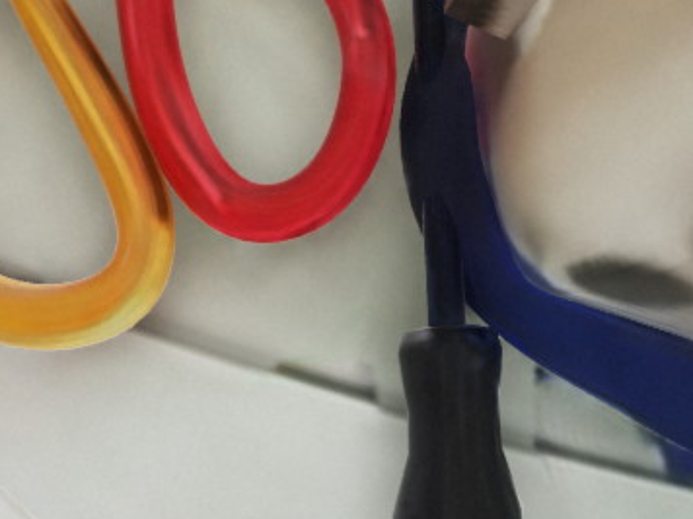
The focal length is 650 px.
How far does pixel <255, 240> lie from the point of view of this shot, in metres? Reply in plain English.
Seen from the camera, pixel <255, 240> lies at a depth of 0.107 m.
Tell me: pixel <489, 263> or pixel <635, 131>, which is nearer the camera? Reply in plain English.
When pixel <489, 263> and pixel <635, 131> are compared by distance to the camera, the closer is pixel <635, 131>.
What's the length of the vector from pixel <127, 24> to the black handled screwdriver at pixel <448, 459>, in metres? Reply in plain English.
The direct distance between pixel <127, 24> and the black handled screwdriver at pixel <448, 459> works out to 0.092 m.
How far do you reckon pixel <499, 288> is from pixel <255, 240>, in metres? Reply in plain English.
Between pixel <499, 288> and pixel <255, 240>, the distance is 0.042 m.
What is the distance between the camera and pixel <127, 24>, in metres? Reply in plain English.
The camera depth at pixel <127, 24> is 0.106 m.
